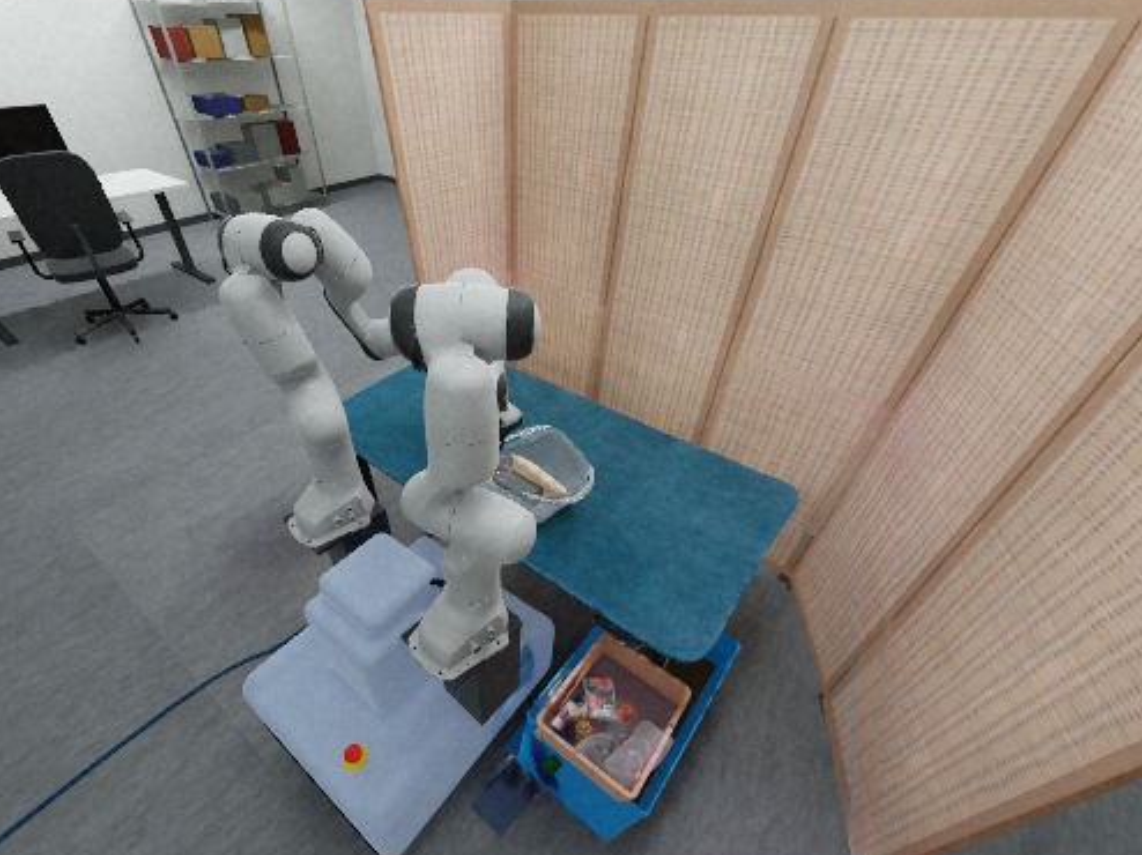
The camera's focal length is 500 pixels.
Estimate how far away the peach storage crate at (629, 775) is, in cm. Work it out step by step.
True size: about 31.6 cm
Edge pixels: (578, 769), (653, 663)
Size in the image = sqrt((653 - 578)^2 + (769 - 663)^2) = 130 px
Depth = focal length * true size / size in the image = 500 * 31.6 / 130 = 121.5 cm
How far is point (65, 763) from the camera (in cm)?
153.5
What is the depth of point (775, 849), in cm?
138.9
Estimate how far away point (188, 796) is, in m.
1.47
